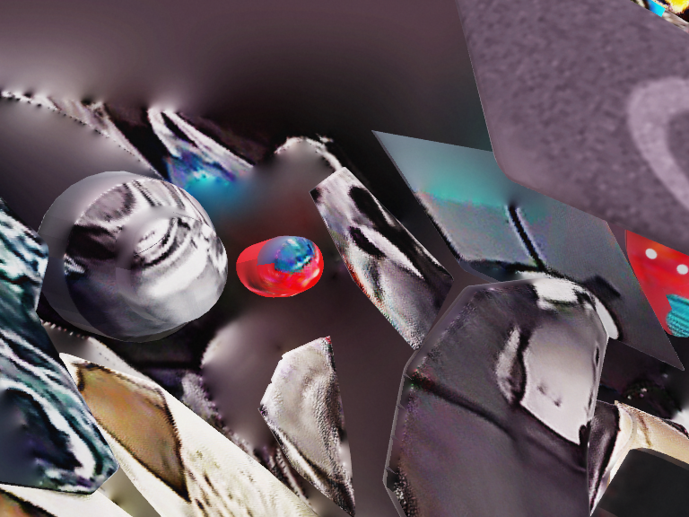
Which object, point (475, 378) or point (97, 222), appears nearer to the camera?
point (475, 378)

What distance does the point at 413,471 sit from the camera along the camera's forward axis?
552mm

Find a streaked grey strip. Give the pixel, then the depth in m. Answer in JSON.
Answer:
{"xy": [362, 235], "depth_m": 0.667}

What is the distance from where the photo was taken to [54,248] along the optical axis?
2.159 feet

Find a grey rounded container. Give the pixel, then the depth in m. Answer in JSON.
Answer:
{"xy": [97, 285], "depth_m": 0.632}

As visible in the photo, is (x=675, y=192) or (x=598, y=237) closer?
(x=675, y=192)

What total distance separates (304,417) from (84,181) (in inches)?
11.10

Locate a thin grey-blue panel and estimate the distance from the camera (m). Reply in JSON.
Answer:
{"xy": [571, 244], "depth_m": 0.625}

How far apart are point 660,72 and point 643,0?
0.58m

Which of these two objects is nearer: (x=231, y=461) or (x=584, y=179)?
(x=584, y=179)

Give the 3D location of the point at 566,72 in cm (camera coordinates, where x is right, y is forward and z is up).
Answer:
(15.8, 57.4, 13.2)

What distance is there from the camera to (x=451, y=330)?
1.981 feet

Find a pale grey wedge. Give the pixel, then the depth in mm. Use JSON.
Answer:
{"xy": [298, 410], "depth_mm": 616}

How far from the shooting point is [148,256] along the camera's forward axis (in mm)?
611

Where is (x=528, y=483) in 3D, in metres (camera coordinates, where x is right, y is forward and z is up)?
(0.125, 0.546, -0.152)

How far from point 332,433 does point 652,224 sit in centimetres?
27.1

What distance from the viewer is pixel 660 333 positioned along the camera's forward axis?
0.59 metres

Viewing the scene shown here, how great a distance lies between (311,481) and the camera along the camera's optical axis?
1.926 feet

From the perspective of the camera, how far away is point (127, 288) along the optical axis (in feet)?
2.02

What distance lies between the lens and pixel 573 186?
54.2 centimetres

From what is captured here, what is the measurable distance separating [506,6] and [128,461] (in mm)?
441
